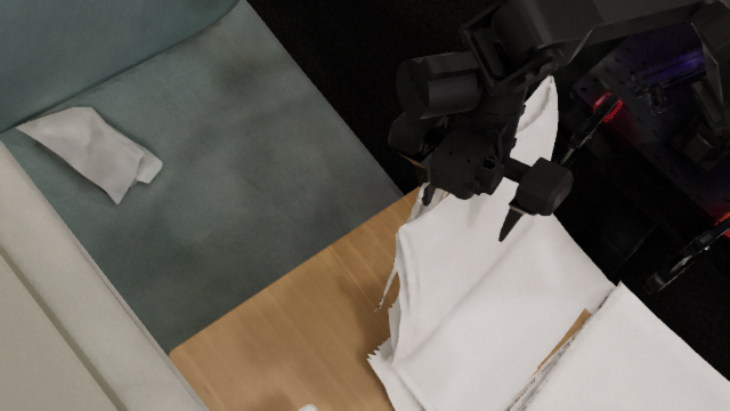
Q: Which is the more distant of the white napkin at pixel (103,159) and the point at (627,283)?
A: the point at (627,283)
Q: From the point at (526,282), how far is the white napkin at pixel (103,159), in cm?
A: approximately 64 centimeters
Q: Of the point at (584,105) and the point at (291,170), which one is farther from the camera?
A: the point at (291,170)
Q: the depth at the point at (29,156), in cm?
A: approximately 188 centimeters
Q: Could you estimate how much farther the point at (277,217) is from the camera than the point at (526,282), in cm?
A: approximately 30 centimeters
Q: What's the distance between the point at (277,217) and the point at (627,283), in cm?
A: approximately 94 centimeters
